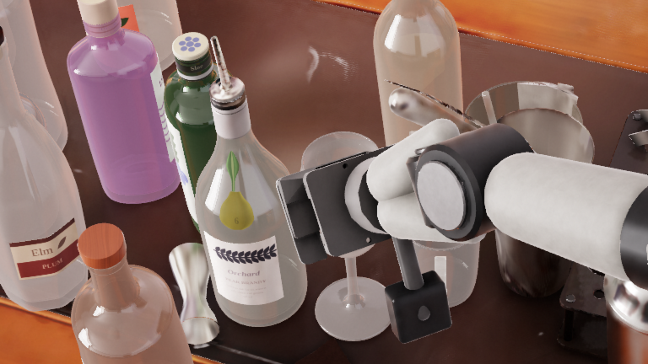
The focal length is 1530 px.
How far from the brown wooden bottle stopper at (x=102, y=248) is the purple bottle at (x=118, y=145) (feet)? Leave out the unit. 1.0
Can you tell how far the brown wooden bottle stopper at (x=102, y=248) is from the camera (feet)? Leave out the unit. 3.7
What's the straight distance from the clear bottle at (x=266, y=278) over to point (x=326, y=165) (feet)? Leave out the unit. 0.7
